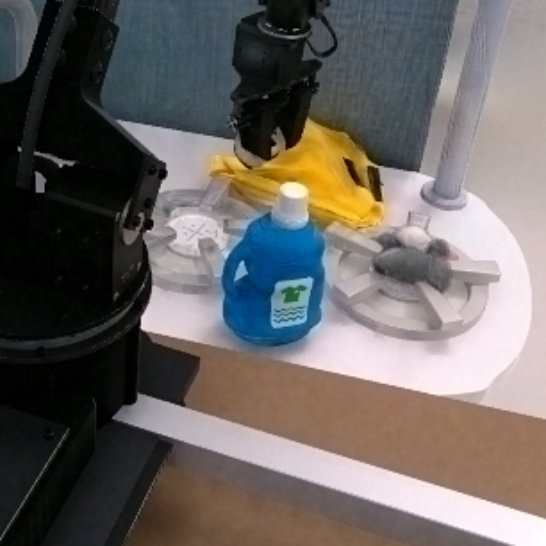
[request] Set the gripper width for the blue detergent bottle located at 288,306: how wide is it?
A) 0.8 inches B) 2.8 inches C) 1.5 inches
[reply] B)
[request] how far apart the blue detergent bottle located at 288,306 and the grey plush toy located at 416,250
A) 1.8 inches B) 3.0 inches C) 5.0 inches
[reply] C)
[request] the depth at the grey plush toy located at 416,250?
A) 28.4 inches B) 55.9 inches
[reply] A)
